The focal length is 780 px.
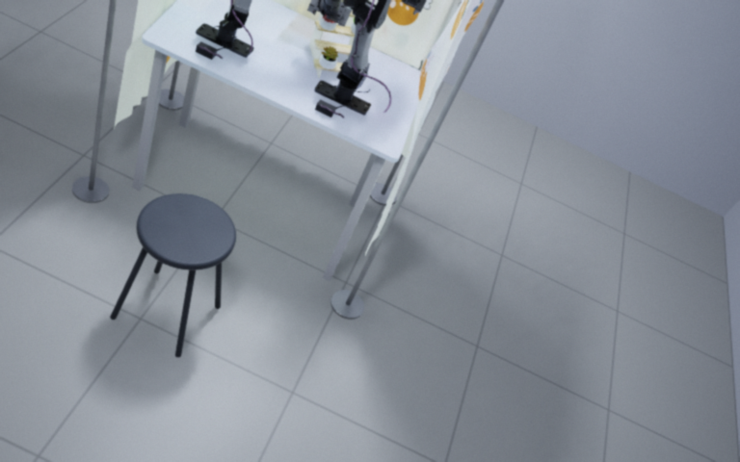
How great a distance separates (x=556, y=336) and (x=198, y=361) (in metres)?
1.570

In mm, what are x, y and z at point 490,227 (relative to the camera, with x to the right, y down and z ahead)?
(585, -16, 3793)

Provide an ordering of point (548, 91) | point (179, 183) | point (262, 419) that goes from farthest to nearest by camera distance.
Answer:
point (548, 91), point (179, 183), point (262, 419)

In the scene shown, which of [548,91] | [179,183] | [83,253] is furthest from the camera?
[548,91]

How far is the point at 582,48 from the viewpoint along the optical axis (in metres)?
4.198

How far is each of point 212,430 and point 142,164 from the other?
1.126m

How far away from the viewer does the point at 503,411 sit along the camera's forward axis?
304.9 cm

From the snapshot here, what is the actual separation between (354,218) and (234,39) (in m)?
0.776

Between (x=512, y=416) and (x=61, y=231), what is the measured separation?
185.9cm

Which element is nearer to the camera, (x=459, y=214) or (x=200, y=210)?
(x=200, y=210)

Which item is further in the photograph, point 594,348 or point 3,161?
point 594,348

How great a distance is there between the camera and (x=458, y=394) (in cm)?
303.4

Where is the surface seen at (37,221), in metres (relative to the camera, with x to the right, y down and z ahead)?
(-1.246, -0.034, 2.933)

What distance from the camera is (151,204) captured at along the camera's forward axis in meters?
2.557

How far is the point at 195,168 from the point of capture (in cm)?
340.0

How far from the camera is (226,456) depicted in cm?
254.6

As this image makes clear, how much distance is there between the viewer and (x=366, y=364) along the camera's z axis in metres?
2.986

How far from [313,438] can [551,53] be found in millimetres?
2588

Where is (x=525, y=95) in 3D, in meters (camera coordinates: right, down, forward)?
(0.887, -0.772, 4.467)

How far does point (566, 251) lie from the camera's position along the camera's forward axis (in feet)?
12.656

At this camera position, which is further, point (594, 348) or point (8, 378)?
point (594, 348)

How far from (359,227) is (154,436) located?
1352 mm

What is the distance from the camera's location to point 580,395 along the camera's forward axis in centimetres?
324.0
